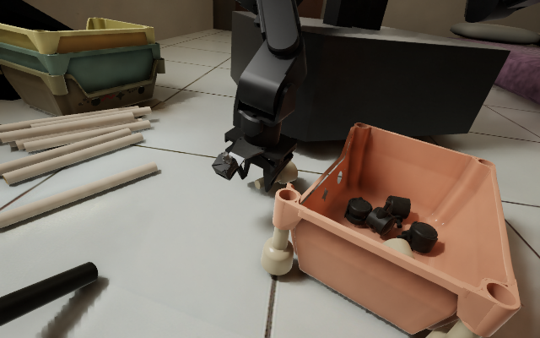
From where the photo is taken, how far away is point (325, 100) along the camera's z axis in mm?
549

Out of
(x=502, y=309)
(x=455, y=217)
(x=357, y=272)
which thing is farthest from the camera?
(x=455, y=217)

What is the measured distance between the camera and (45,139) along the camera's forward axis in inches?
21.33

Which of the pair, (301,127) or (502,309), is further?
(301,127)

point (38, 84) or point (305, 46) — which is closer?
point (305, 46)

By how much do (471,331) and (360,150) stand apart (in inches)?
12.90

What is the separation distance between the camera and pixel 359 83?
551mm

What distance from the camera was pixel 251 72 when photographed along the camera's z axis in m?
0.363

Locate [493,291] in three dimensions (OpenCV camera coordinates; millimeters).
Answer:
(186, 102, 227)

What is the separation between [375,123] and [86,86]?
67.9 centimetres

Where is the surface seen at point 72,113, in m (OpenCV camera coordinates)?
(-0.472, -0.132, 0.650)

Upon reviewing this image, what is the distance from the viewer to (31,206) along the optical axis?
1.259ft

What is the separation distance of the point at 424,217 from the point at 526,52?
5.543 feet

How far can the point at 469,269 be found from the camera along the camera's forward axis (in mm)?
306

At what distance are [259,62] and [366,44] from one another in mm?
260

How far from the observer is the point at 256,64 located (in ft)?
1.201

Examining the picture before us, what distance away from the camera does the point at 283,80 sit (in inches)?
13.77

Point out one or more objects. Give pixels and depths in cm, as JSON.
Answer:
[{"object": "salmon plastic bin", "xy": [479, 296], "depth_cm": 21.2}, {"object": "teal plastic bin", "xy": [113, 73], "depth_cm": 69.1}, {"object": "beige tube", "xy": [88, 133], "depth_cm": 58.3}, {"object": "black caster", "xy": [385, 221], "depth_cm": 40.7}, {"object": "yellow plastic bin", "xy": [108, 38], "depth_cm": 65.4}, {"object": "brown plastic bin", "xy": [52, 99], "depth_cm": 61.5}]
